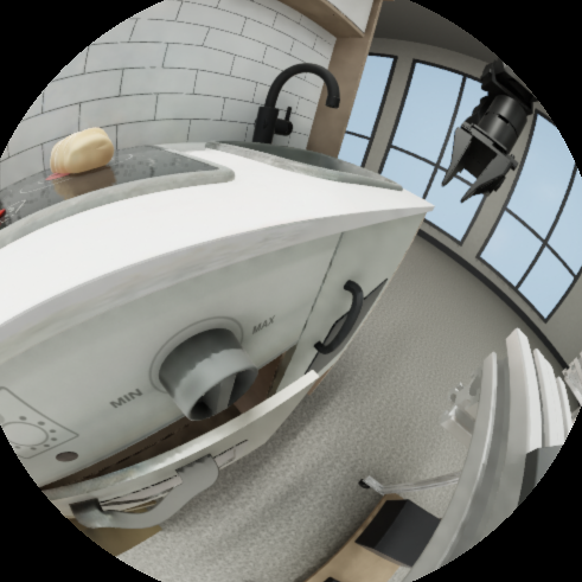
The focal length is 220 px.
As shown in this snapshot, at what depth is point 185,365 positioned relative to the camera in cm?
6.5

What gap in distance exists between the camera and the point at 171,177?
0.066 meters

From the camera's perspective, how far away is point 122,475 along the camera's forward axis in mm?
65

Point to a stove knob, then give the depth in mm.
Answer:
(194, 378), 63 mm

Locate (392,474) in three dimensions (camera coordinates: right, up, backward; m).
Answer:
(0.354, -0.629, -0.501)

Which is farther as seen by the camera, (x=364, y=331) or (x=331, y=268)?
(x=364, y=331)

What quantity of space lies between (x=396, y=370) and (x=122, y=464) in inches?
40.11

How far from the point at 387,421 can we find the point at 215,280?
0.870 meters

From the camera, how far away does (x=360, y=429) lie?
631mm

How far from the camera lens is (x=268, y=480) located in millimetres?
455

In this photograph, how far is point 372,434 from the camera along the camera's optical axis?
2.036 ft

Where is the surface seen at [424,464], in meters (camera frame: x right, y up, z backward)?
(0.512, -0.654, -0.528)

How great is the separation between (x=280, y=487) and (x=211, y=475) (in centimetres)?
55.1

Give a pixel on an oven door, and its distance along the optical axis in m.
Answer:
[190, 479], 0.099 m

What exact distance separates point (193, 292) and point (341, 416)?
77.3cm

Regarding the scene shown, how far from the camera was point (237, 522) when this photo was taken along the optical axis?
334 mm

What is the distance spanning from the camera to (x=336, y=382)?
2.518 feet

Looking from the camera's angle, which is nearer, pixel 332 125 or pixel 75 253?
pixel 75 253

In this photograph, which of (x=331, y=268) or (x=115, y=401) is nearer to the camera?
(x=115, y=401)
